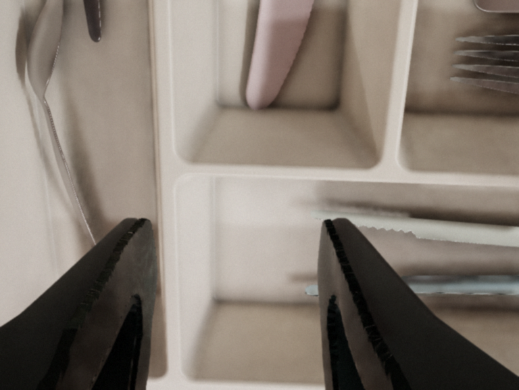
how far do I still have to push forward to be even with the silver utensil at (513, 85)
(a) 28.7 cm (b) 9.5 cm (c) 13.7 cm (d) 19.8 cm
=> c
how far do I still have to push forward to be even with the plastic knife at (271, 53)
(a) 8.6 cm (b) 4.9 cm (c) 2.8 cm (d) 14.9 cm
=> d
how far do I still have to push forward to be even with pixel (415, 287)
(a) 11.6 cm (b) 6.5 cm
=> a
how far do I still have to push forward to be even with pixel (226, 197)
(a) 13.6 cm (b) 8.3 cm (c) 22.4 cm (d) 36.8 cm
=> a
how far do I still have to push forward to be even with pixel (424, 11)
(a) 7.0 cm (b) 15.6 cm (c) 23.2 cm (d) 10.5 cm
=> b
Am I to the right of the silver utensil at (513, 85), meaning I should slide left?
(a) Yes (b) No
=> b
